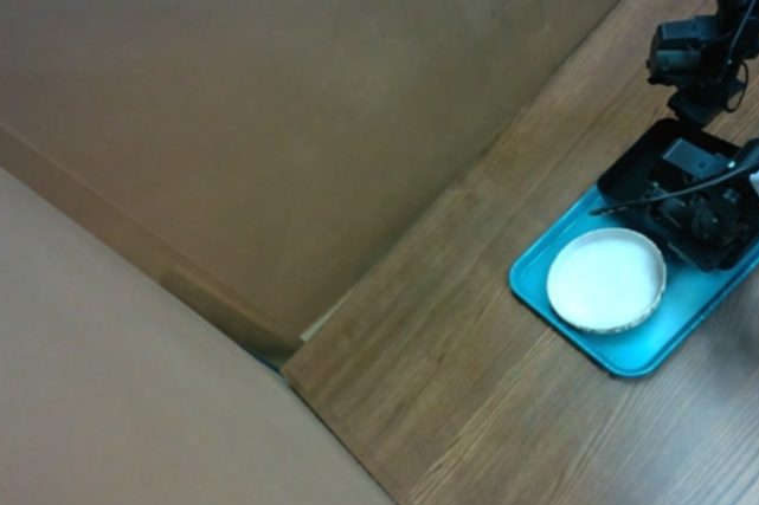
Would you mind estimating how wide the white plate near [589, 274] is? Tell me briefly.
Probably around 182 mm.
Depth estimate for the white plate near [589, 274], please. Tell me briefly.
It's 941 mm away.
